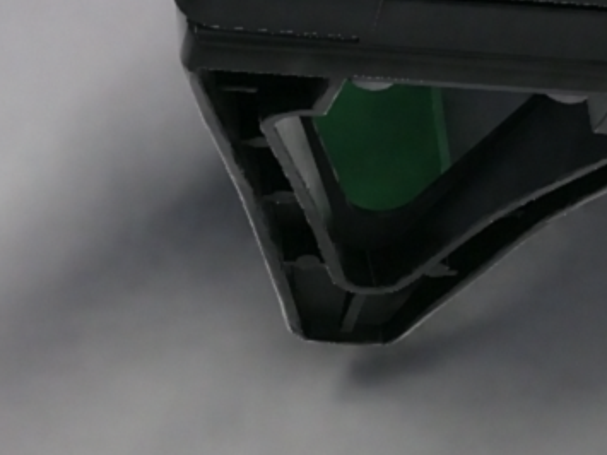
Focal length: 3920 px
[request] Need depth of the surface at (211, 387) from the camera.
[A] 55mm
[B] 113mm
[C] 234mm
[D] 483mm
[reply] D
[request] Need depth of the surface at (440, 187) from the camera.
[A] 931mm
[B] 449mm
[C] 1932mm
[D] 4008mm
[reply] B
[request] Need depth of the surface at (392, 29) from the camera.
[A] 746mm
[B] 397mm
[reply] B
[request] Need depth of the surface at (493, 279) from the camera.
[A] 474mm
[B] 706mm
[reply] A
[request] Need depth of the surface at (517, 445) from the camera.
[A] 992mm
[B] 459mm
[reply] B
